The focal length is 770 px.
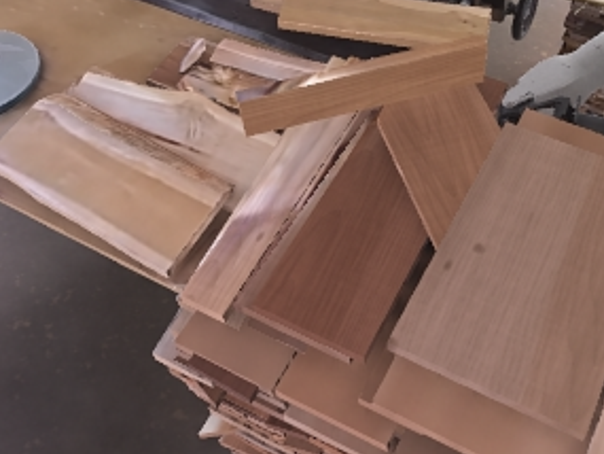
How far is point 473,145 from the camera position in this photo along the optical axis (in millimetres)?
1060

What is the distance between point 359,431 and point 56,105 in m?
1.002

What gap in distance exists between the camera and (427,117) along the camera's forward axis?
1096 mm

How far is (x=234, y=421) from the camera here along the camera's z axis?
114.9cm

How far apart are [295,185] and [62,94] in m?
0.758

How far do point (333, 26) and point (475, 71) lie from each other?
2.116ft

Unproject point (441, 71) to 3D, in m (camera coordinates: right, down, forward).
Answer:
(0.202, -0.224, 1.082)

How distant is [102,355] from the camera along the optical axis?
237.8 centimetres

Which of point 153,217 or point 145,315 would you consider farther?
point 145,315

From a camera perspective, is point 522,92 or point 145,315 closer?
point 522,92

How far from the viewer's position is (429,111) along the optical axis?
1.102 m

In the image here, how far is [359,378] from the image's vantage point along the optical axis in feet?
3.174

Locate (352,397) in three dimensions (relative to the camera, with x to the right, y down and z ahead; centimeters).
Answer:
(6.5, 20.0, 95.6)

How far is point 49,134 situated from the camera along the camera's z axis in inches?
62.54

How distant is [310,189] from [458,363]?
0.341 meters

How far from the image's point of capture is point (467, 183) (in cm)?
102.6
